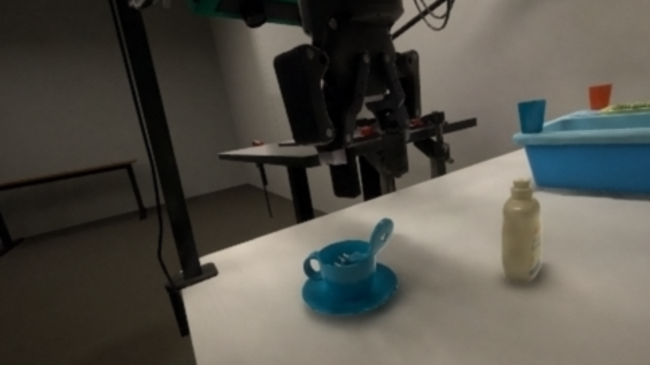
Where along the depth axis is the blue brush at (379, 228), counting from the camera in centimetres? 24.0
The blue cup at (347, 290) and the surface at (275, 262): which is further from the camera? surface at (275, 262)
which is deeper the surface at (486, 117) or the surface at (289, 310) surface at (486, 117)
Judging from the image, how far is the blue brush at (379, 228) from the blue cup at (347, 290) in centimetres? 7.5
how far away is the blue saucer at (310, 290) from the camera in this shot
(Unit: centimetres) 31.3
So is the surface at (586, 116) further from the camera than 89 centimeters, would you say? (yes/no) No.
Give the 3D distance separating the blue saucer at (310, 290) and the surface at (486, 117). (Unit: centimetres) 120.1
